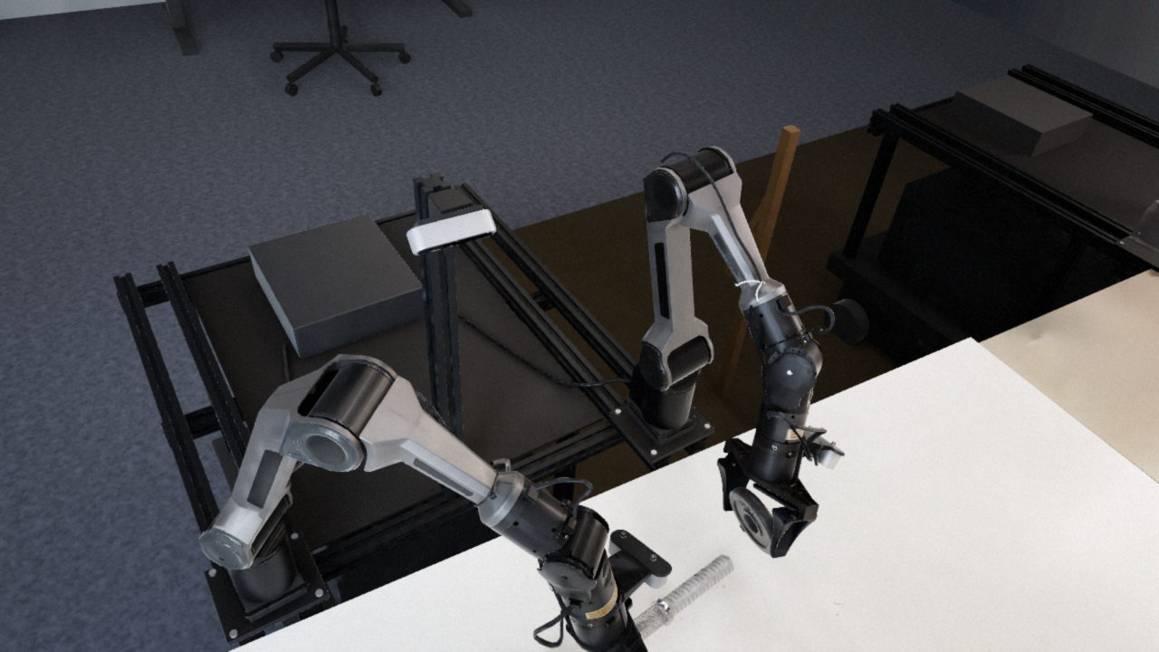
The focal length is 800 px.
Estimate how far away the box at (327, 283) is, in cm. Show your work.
True size ≈ 23.8 cm
Edge pixels: (270, 303), (402, 259)
Size in pixels = √((402 - 270)² + (303 - 259)²) = 139 px
Depth = focal length · true size / size in pixels = 800 · 23.8 / 139 = 137.0 cm
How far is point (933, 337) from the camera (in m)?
2.285
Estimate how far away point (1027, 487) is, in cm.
122.1
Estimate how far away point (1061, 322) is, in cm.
152.6
